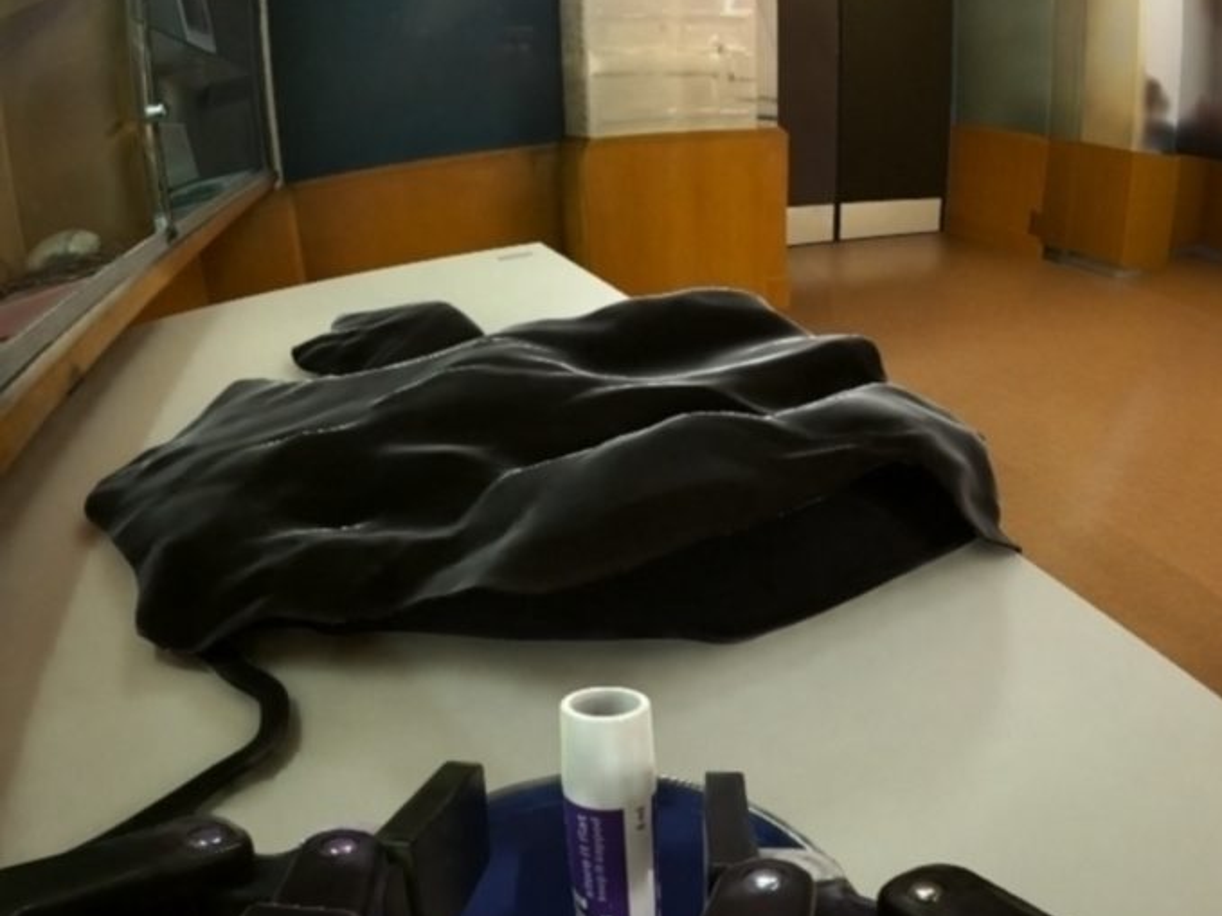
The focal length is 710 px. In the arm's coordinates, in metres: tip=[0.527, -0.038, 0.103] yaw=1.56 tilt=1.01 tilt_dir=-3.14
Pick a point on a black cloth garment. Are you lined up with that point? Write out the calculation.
Black cloth garment: pixel (564, 479)
Spot straight below the gripper: (608, 879)
Gap right in the image ≈ -0.036 m
Gap up in the image ≈ 0.184 m
Image right, in the arm's axes = (cos(yaw), sin(yaw)) = (cos(1.56), sin(1.56)) = (0.011, 1.000)
Image up, in the arm's axes = (-sin(yaw), cos(yaw)) = (-1.000, 0.011)
Move = gap right · image right + gap up · image up = -0.036 · (0.011, 1.000) + 0.184 · (-1.000, 0.011) = (-0.184, -0.034) m
Target = tip + move = (0.527, -0.038) + (-0.184, -0.034) = (0.343, -0.072) m
Distance to move = √((-0.184)² + (-0.034)²) = 0.187 m
Lined up (within 0.02 m)? 0.187 ≥ 0.02, so no
